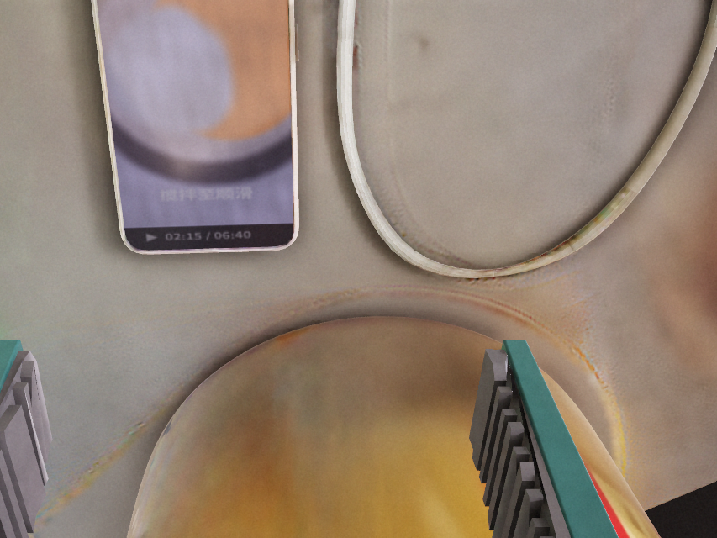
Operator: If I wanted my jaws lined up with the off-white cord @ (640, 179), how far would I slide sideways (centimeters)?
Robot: Right by 15.3 cm
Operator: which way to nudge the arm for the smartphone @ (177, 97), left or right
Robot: Left
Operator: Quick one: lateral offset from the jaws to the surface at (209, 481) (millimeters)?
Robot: Left by 24 mm
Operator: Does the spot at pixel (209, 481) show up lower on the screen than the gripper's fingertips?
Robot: Yes
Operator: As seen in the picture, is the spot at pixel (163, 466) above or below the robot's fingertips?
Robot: Below
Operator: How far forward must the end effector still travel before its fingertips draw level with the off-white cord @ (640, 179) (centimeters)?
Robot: 18.7 cm
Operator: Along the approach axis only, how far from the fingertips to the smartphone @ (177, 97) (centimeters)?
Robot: 18.9 cm
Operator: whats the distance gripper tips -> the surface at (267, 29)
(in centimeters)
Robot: 19.4 cm
